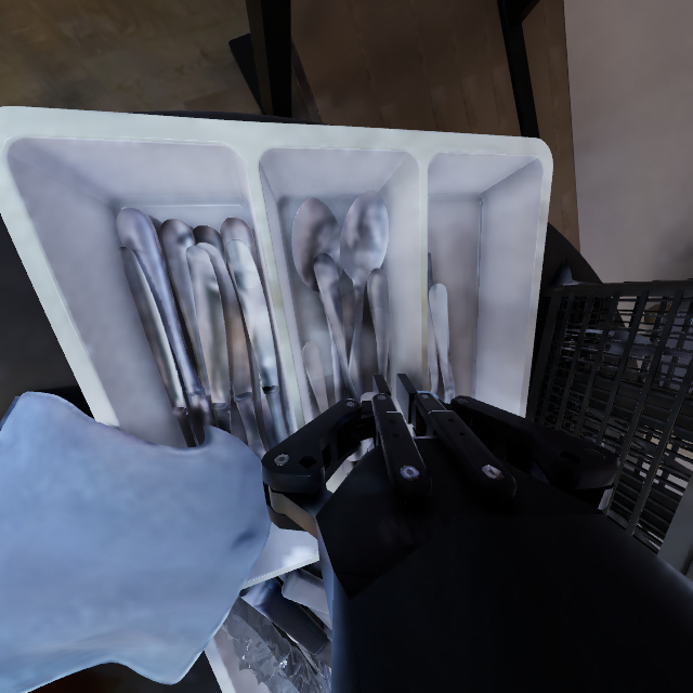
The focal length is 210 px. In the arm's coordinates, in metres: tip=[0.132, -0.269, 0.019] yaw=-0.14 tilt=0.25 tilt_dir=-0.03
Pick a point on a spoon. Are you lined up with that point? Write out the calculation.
Spoon: pixel (367, 235)
Going straight down, the gripper lands at: (383, 381)
Error right in the picture ≈ -0.011 m
Error up in the picture ≈ 0.115 m
Picture right, in the arm's axes = (cos(yaw), sin(yaw)) = (cos(-0.14), sin(-0.14)) = (0.990, -0.140)
Picture up, in the arm's axes = (-sin(yaw), cos(yaw)) = (0.140, 0.990)
Move = error right · picture right + error up · picture up = -0.011 · (0.990, -0.140) + 0.115 · (0.140, 0.990) = (0.005, 0.115) m
Goal = tip + move = (0.132, -0.269) + (0.005, 0.115) = (0.137, -0.154) m
Distance to move = √(0.005² + 0.115²) = 0.115 m
Lined up (within 0.02 m)? 0.115 ≥ 0.02, so no
